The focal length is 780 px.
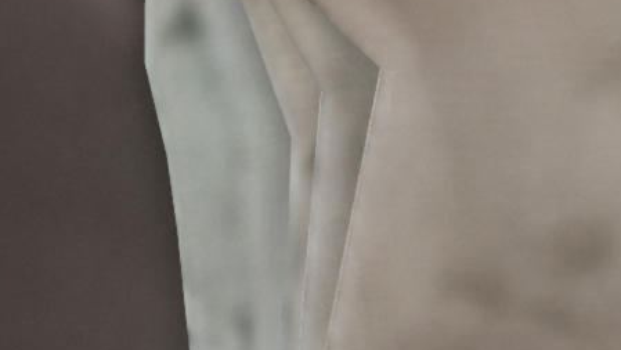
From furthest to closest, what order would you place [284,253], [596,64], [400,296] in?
1. [284,253]
2. [400,296]
3. [596,64]

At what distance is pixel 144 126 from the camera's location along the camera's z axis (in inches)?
6.08

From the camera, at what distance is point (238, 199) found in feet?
0.507

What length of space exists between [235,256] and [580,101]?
0.256 ft

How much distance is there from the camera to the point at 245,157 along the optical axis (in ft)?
0.490

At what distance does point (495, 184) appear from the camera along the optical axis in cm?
12.3

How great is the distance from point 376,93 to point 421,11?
0.053 feet

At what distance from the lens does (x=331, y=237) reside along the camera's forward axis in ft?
0.454

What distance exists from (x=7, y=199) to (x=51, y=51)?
1.41 inches

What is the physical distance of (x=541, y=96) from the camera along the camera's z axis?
0.116m

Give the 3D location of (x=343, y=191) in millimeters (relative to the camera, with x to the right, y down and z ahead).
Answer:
(6, 3, 134)

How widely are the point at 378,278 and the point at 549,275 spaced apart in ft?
0.095

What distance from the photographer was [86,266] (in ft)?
0.564

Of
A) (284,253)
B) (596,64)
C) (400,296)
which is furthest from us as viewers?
(284,253)

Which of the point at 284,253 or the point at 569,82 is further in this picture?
the point at 284,253

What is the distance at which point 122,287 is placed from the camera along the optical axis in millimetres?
176

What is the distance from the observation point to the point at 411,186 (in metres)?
0.125

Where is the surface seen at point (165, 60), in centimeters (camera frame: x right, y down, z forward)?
(-2.6, -2.0, 13.8)

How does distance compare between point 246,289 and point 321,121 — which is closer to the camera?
point 321,121

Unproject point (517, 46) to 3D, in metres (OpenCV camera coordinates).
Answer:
(0.030, -0.019, 0.112)

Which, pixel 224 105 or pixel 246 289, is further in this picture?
pixel 246 289

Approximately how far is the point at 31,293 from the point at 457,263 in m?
0.099

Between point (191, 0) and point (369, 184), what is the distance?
0.044 metres
